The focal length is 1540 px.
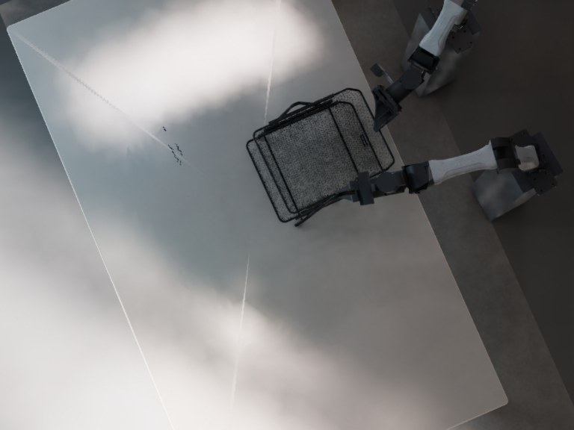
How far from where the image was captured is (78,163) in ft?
15.342

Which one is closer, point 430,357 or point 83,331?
point 430,357

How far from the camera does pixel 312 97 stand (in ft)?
15.435

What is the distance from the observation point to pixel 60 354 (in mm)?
5345

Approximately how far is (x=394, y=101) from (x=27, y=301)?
1.635m

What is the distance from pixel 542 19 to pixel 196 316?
1779mm

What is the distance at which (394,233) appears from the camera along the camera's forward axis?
4657mm

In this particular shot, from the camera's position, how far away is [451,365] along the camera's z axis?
461.1 cm

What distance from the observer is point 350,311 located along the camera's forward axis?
182.21 inches

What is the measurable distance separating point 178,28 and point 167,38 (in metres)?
0.046

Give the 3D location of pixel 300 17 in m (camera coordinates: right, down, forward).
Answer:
(0.042, -0.606, 4.734)

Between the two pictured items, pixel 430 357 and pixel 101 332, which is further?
pixel 101 332

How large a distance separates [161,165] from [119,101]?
23.4cm

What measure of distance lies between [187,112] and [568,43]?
5.084ft

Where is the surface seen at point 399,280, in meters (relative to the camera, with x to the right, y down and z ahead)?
(0.338, 0.196, 4.640)

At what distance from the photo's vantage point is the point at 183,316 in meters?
4.624

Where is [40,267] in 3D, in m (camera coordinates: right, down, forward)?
(-0.858, 0.184, 5.380)

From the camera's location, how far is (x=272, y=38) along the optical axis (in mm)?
4725

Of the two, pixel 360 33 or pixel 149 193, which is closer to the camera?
pixel 149 193

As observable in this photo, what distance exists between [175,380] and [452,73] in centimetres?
150.0

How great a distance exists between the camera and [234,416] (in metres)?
4.589
